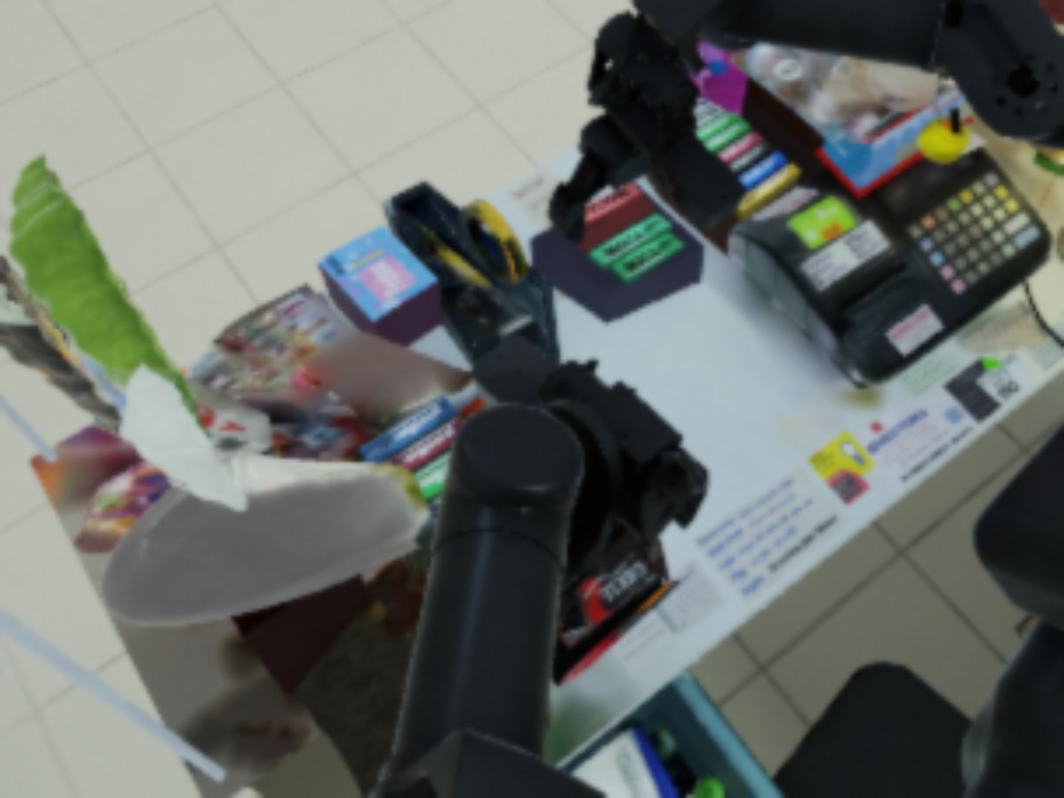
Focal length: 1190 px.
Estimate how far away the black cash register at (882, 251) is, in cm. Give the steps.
Physical size ≈ 27.8 cm
Endpoints: (790, 321), (999, 164)
Size in pixels = sqrt((999 - 790)^2 + (321 - 164)^2) = 261 px
Distance = focal length * physical size / size in pixels = 1190 * 27.8 / 261 = 126.8 cm
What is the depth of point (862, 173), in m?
1.161
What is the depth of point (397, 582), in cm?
100.5
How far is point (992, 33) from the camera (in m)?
0.855
